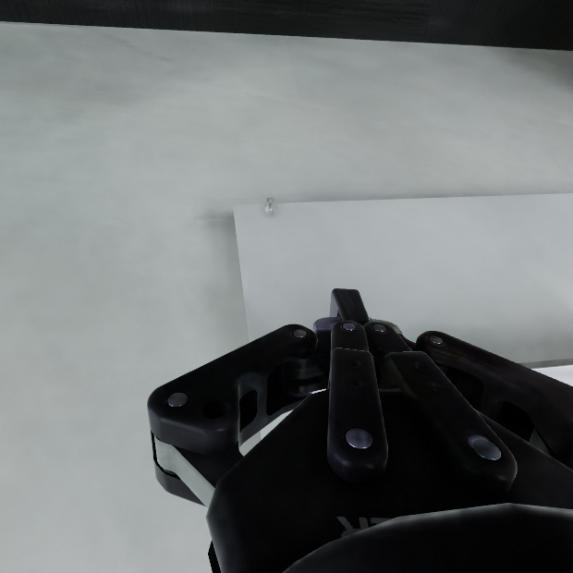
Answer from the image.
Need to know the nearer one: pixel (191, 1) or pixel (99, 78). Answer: Of pixel (99, 78) and pixel (191, 1), the one nearer the lens is pixel (99, 78).
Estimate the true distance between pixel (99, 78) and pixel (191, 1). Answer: The distance from pixel (99, 78) to pixel (191, 1) is 39.7 cm.
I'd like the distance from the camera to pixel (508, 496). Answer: The depth of pixel (508, 496) is 6.7 cm.
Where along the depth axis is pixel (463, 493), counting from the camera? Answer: The range from the camera to pixel (463, 493) is 6.8 cm.
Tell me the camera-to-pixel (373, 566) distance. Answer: Pixel (373, 566) is at a depth of 3.6 cm.
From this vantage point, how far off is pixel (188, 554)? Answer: In this image, the depth of pixel (188, 554) is roughly 22.2 cm.
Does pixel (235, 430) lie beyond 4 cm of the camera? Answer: Yes.
